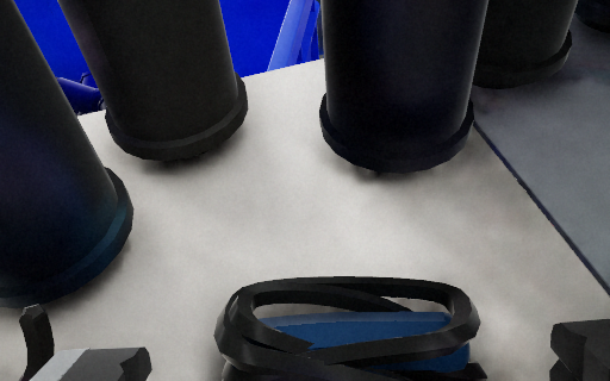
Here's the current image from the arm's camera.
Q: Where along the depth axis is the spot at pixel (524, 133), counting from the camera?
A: 0.157 metres
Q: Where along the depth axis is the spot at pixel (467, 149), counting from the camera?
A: 0.154 metres
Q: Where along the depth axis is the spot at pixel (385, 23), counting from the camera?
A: 0.110 metres
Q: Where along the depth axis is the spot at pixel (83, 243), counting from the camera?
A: 0.122 metres
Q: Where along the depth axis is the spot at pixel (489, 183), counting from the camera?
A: 0.144 metres
